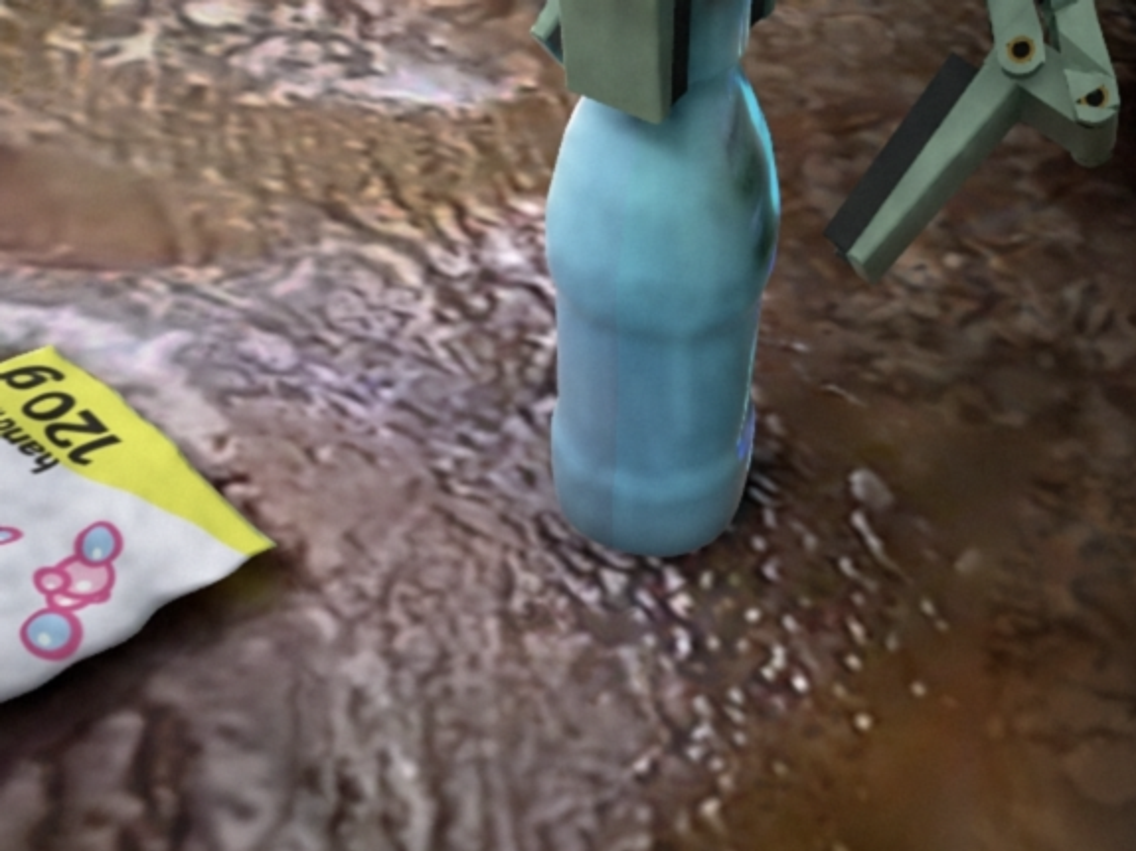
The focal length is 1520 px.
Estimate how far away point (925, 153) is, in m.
0.339
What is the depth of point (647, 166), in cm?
32.3
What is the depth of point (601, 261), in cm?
33.8
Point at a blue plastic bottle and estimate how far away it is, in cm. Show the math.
Position in the image: (672, 275)
Endpoints: (555, 309), (760, 309)
Size in pixels = 760 - 555 = 205 px
Real size ≈ 4.9 cm
Distance from the camera = focal length * real size / size in pixels = 1520 * 4.9 / 205 = 36.3 cm
